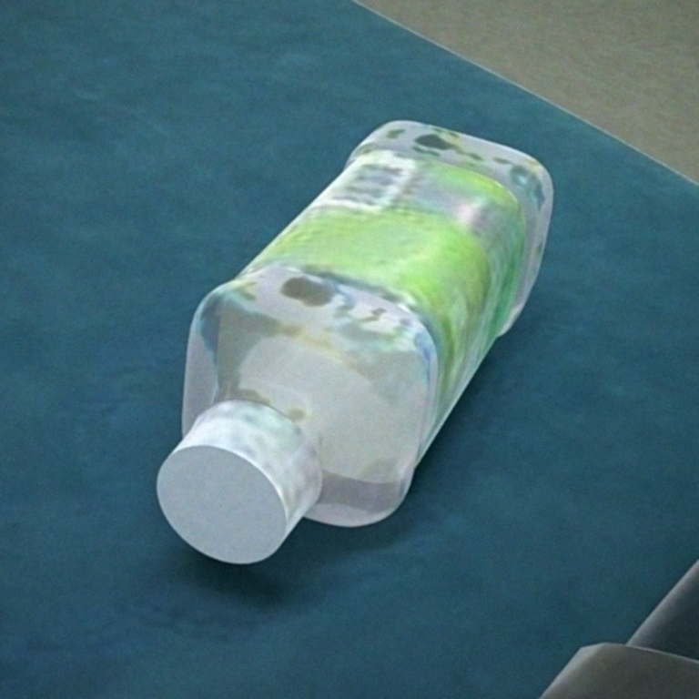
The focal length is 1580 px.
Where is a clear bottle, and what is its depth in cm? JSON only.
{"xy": [359, 300], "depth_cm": 36.8}
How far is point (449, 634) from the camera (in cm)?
35.4
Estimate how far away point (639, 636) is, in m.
0.35
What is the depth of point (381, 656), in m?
0.35
